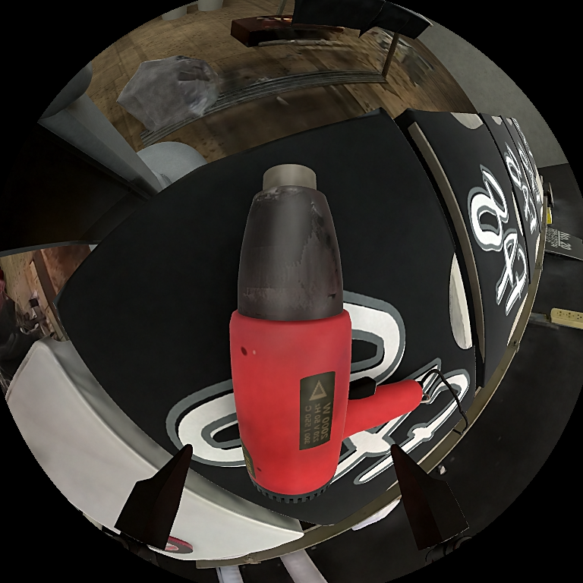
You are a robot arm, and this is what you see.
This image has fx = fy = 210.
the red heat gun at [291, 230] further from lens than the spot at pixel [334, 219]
No.
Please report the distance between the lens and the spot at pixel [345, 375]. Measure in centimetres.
10.3 centimetres from the camera.
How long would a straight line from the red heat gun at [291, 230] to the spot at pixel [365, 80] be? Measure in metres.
My estimate is 1.906 metres.
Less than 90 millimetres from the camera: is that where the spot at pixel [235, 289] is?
No.
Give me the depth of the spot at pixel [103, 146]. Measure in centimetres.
Estimated at 12.9 centimetres.
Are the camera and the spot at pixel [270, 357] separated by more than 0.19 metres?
No.
